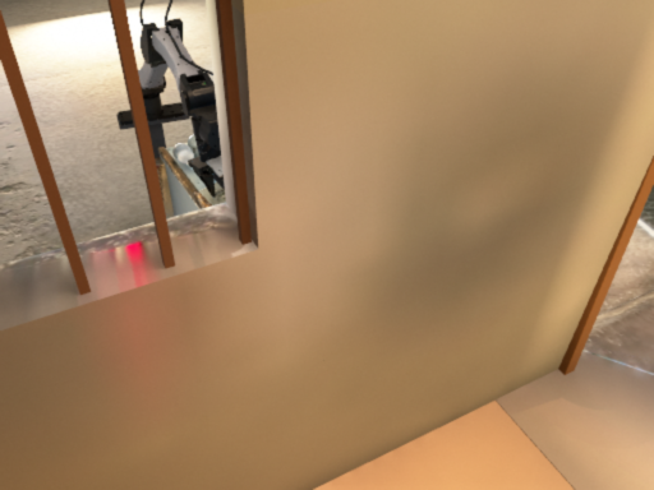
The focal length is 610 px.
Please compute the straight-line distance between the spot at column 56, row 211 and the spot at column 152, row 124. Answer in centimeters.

about 109 cm

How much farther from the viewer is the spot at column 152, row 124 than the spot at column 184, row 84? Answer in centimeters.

about 49 cm

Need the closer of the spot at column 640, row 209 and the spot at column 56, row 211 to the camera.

the spot at column 56, row 211

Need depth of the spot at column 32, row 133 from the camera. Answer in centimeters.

about 75 cm

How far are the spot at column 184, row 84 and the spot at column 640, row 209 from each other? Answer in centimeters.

about 117 cm

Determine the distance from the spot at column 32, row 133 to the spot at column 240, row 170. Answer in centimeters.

about 29 cm

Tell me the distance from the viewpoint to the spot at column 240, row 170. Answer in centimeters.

about 93 cm

